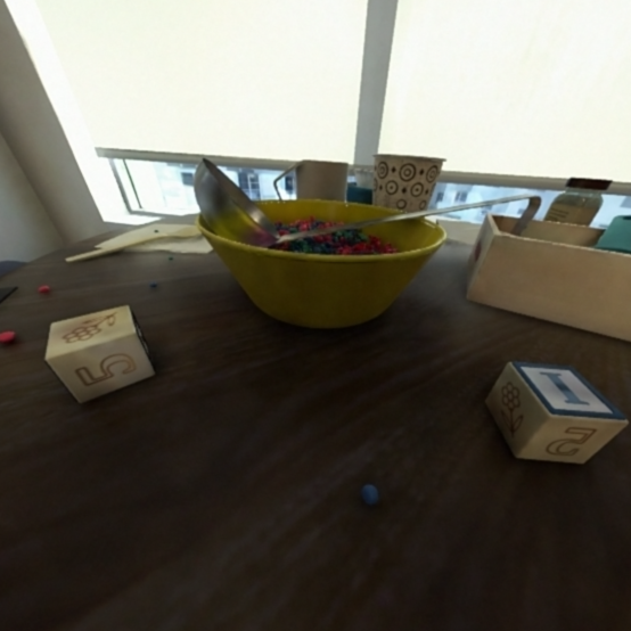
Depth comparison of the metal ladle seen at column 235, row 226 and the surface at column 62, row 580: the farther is the metal ladle seen at column 235, row 226.
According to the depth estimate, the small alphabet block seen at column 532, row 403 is 0.09m from the camera.
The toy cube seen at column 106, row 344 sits 0.11m from the camera.
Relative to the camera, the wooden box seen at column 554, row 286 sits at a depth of 0.17m.
